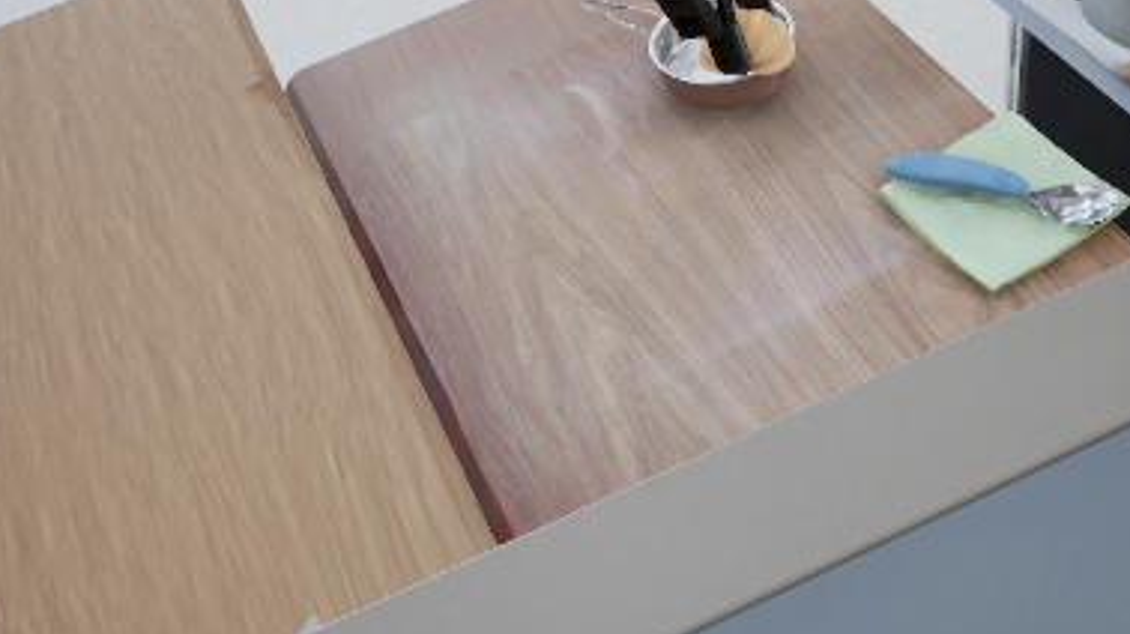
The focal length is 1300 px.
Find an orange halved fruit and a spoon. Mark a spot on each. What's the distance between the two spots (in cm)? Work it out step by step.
Orange halved fruit: at (769, 46), depth ≈ 82.0 cm
Spoon: at (999, 183), depth ≈ 76.2 cm
Difference across the image ≈ 15.8 cm
Depth difference = 82.0 - 76.2 = 5.8 cm
Total distance = √(difference across the image² + depth difference²) = √(15.8² + 5.8²) = 16.8 cm
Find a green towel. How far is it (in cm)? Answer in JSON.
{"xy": [1002, 249], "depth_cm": 74.9}
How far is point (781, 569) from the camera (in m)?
0.396
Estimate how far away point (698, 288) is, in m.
0.778
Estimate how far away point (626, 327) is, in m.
0.767
